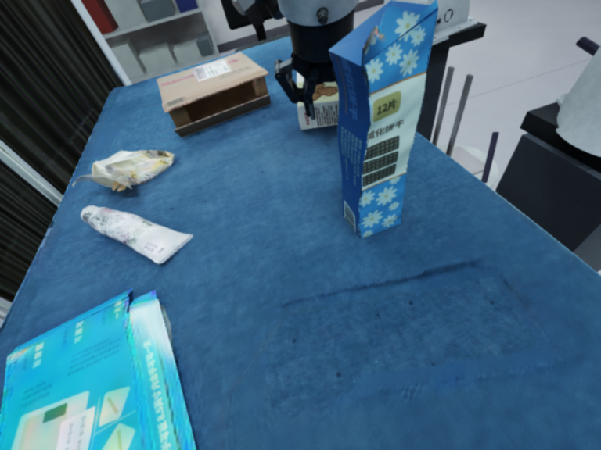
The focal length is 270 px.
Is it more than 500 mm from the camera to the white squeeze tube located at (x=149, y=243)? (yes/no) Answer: No
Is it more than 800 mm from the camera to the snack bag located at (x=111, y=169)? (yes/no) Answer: No
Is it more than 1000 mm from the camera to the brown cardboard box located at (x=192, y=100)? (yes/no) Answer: No
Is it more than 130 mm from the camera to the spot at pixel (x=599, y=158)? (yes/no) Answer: Yes
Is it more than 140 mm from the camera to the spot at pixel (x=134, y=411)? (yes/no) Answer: Yes
